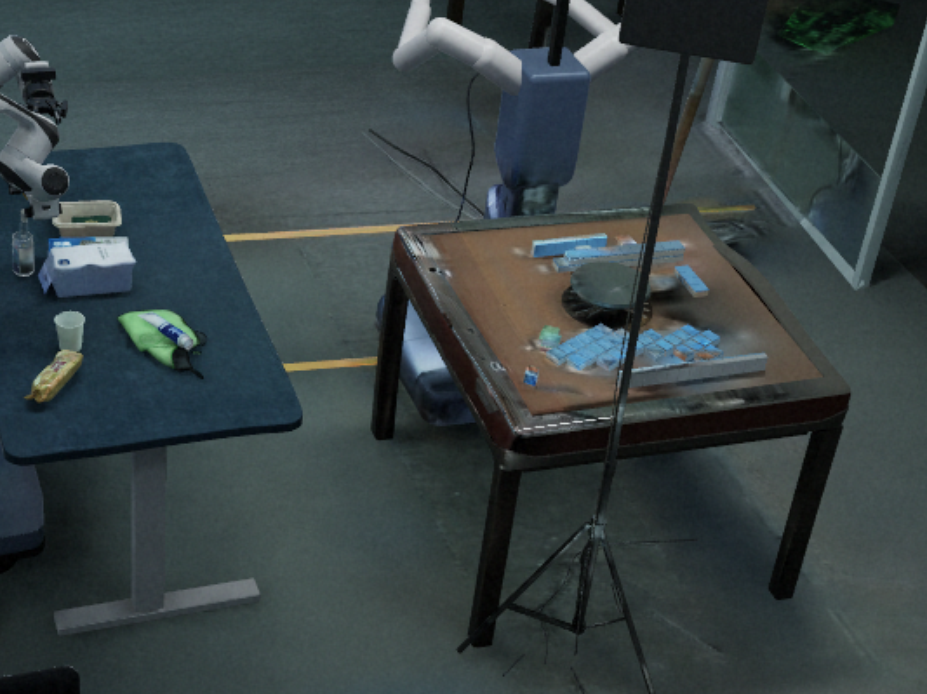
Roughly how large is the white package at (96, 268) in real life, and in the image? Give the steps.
Physical size ≈ 26.0 cm
Edge pixels: (38, 274), (133, 265)
Apparent size = sqrt((133 - 38)^2 + (274 - 265)^2) = 95 px
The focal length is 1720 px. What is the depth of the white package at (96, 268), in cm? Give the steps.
Distance = focal length * physical size / apparent size = 1720 * 26.0 / 95 = 470.7 cm
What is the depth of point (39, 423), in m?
4.10
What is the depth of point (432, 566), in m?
4.93
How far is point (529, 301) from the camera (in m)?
4.75
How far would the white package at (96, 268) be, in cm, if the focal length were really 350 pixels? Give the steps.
Distance = focal length * physical size / apparent size = 350 * 26.0 / 95 = 95.8 cm
